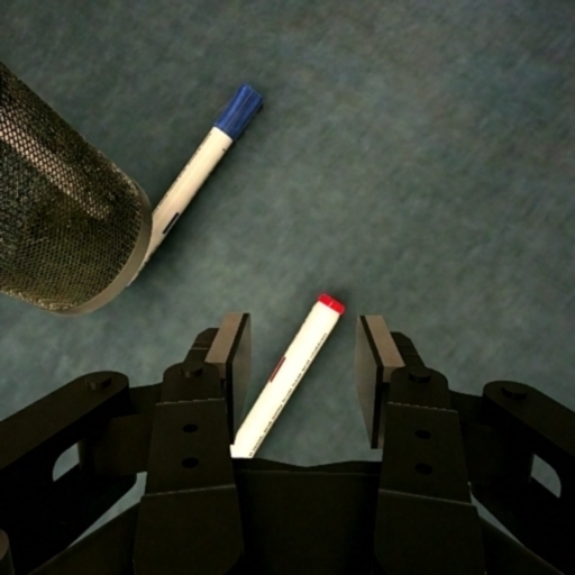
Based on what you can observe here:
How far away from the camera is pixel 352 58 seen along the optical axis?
316 millimetres

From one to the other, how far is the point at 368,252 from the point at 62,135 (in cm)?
16.6

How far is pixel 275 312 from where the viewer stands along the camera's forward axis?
0.307 metres

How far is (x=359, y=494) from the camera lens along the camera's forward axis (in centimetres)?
7.9

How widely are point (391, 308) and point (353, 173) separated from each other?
3.22 inches

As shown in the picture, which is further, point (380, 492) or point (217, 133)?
point (217, 133)

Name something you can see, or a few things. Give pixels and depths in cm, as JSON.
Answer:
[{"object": "blue-capped marker", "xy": [175, 195], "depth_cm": 32.1}, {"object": "black pen cup", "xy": [105, 268], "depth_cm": 24.1}, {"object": "red-capped marker", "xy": [255, 421], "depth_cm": 28.6}]

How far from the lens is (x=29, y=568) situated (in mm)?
90

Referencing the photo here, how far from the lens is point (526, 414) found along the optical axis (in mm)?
99

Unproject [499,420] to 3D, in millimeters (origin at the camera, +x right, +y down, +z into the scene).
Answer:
(42, 26, 103)

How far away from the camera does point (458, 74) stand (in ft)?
0.968

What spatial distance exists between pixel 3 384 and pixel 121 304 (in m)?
0.104

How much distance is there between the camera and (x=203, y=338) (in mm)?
145

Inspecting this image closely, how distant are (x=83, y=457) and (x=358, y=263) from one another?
0.694 ft

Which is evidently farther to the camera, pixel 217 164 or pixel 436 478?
pixel 217 164

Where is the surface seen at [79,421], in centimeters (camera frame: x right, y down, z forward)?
(-3.8, 2.5, 9.6)

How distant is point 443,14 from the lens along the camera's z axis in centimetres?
30.3

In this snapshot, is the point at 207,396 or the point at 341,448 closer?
the point at 207,396
